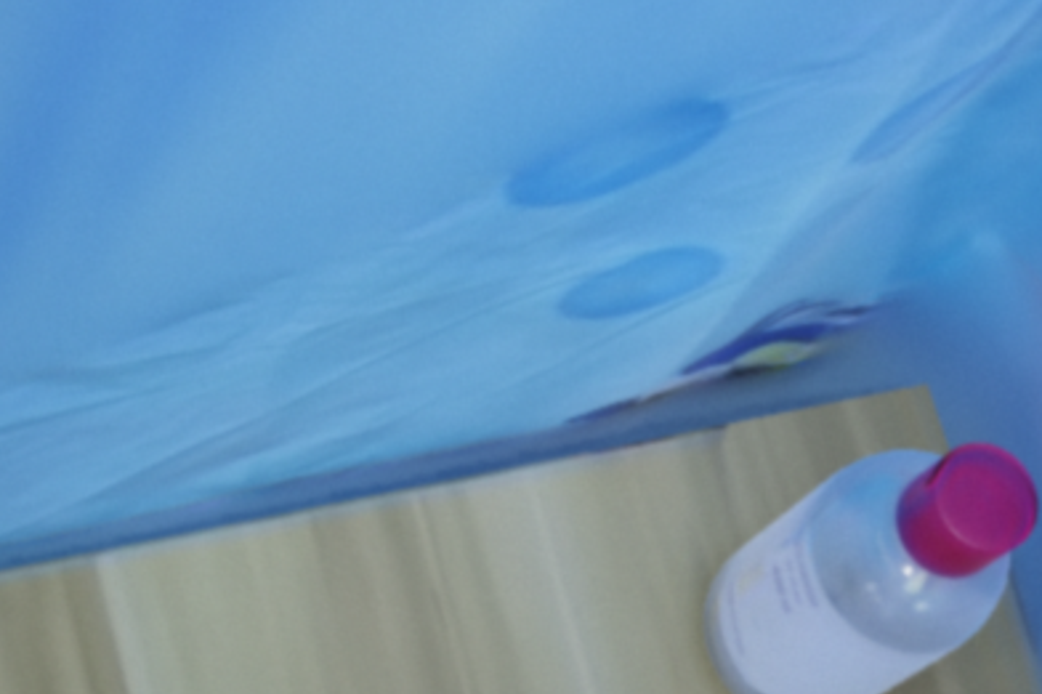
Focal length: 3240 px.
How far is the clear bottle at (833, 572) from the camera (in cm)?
117.0
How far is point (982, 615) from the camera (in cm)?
114.2
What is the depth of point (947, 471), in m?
1.099
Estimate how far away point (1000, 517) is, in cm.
110.0
